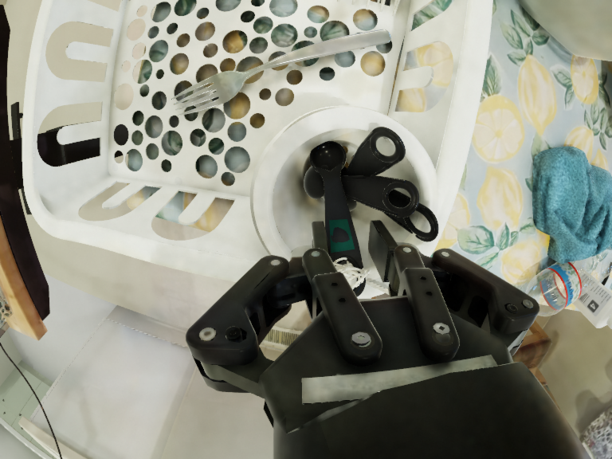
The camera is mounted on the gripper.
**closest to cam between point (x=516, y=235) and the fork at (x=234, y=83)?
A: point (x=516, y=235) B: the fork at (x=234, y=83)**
B

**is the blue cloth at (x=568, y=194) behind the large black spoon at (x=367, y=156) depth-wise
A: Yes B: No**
A

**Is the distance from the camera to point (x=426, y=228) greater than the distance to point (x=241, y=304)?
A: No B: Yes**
B

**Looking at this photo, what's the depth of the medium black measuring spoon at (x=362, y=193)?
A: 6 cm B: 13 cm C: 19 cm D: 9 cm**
C

